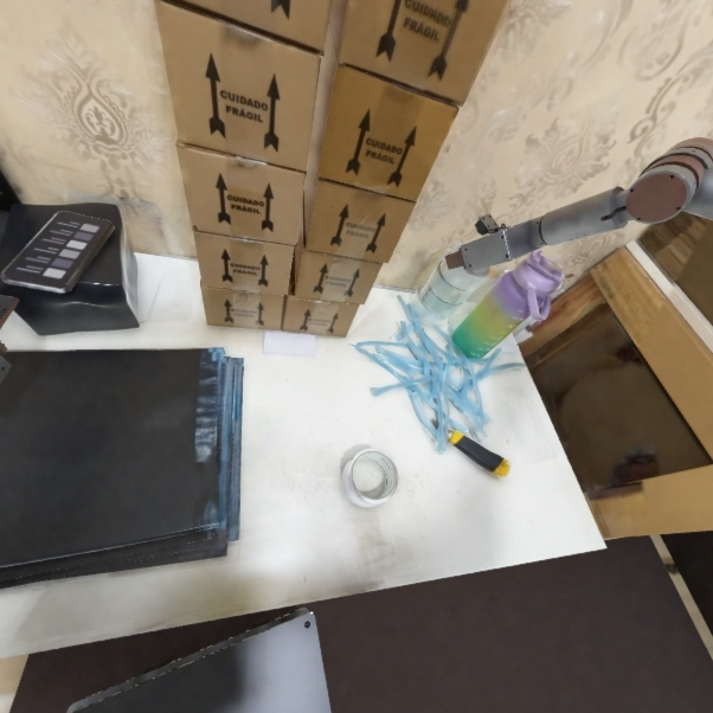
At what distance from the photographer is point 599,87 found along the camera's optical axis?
1.680 ft

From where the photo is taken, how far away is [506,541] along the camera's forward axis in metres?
0.580

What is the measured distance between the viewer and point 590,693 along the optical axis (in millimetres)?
1086

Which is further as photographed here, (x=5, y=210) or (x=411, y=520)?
(x=5, y=210)

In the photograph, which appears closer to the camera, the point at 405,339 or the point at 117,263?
the point at 117,263

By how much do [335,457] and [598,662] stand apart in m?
1.462

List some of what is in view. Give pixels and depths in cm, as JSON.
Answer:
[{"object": "black wrapped package", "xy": [110, 291], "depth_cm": 51.9}, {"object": "brown box", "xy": [210, 196], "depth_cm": 42.0}]

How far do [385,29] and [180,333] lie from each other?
0.563 metres

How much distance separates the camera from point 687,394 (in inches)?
25.66

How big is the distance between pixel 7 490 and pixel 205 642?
0.802 m

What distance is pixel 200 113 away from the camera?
0.345 m

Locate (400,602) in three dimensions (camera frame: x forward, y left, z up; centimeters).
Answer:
(108.1, -15.7, -85.3)

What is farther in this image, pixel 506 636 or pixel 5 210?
pixel 506 636

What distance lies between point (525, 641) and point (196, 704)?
44.07 inches

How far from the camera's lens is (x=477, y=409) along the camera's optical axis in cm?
70.4

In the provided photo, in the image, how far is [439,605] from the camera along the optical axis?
3.629 ft

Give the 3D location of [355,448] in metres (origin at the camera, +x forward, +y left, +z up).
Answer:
(0.598, -0.001, -0.176)

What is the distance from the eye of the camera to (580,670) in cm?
111.5
